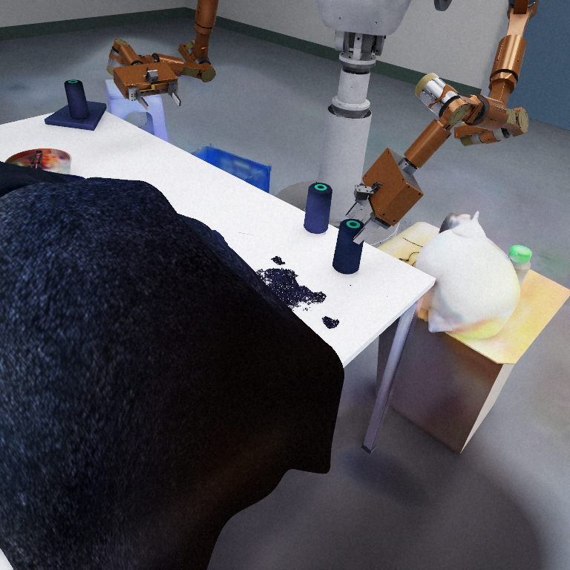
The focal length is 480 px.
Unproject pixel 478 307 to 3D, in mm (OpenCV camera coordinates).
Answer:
(423, 50, 1042)

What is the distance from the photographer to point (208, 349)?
63.1 cm

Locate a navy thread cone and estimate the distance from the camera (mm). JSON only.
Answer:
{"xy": [320, 211], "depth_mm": 1127}

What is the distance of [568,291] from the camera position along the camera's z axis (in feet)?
4.163

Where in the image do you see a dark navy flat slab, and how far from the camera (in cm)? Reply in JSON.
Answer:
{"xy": [61, 118], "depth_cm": 158.4}

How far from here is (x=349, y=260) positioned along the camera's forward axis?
1.023 metres

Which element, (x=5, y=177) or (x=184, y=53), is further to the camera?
(x=184, y=53)

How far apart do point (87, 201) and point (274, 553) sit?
3.463ft

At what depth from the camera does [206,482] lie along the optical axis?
2.167 feet

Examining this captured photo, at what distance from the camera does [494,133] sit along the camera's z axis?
1.109 m

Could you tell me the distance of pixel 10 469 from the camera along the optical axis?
0.573 metres

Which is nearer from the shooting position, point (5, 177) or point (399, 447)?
point (5, 177)

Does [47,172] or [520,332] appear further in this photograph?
[520,332]

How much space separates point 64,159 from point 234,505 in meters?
1.055

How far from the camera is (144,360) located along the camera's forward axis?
579 millimetres

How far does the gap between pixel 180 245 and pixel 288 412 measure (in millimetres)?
305

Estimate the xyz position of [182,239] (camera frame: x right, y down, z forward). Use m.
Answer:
(-0.140, -0.062, 0.648)

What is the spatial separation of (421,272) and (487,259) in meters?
0.152

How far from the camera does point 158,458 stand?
0.606 m

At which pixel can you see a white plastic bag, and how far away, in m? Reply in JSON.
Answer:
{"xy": [459, 302], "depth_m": 1.061}
